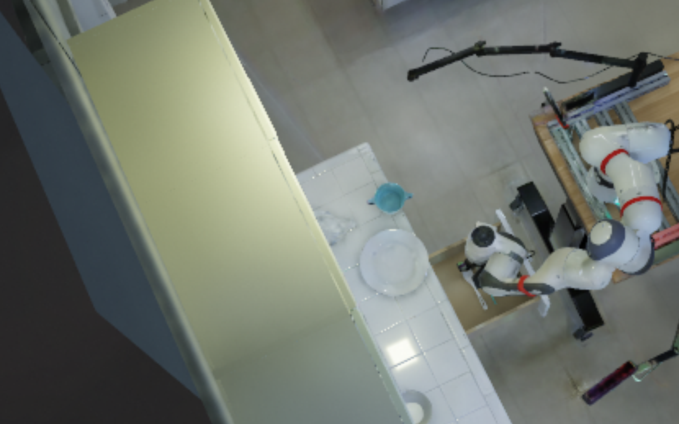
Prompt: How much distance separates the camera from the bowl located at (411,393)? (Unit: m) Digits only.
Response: 3.63

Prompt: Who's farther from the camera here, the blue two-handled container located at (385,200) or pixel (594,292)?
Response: pixel (594,292)

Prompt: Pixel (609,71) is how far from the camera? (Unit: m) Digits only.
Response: 4.93

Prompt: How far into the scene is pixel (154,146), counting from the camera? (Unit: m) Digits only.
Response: 2.48

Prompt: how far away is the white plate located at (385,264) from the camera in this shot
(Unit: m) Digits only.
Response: 3.79

